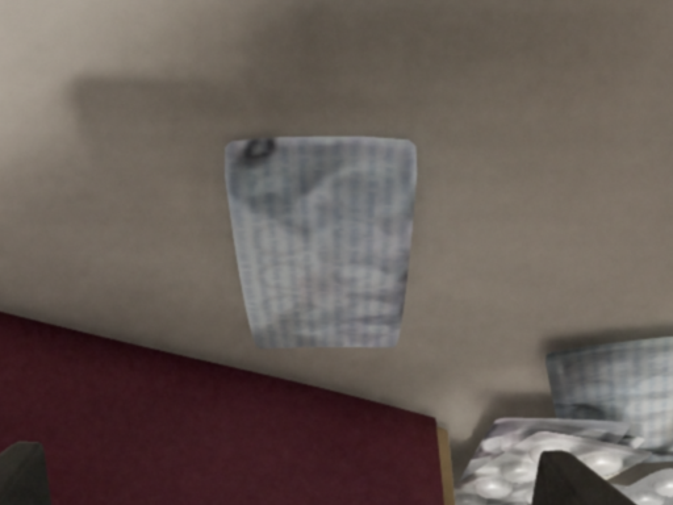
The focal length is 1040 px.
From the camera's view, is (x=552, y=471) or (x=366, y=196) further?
(x=366, y=196)

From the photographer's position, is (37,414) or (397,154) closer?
(397,154)

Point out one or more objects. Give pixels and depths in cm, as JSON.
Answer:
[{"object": "loose blister pack", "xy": [352, 276], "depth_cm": 20.7}]

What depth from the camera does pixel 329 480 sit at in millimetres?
249

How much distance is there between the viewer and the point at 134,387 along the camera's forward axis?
23.5 centimetres

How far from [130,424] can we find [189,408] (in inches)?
0.63

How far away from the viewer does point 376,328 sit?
231 millimetres

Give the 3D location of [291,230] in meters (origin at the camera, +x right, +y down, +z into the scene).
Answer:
(-0.008, -0.004, 0.193)

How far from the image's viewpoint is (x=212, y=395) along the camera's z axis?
0.803 ft

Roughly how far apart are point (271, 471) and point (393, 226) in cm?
7.9

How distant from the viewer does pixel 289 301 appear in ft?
0.711

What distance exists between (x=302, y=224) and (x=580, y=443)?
4.29 inches

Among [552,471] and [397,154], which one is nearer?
[552,471]

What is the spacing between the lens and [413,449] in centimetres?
27.0

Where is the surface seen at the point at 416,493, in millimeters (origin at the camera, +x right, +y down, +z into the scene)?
(20, 61, 263)

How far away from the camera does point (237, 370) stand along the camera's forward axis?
0.253 meters

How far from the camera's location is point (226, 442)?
0.784 feet
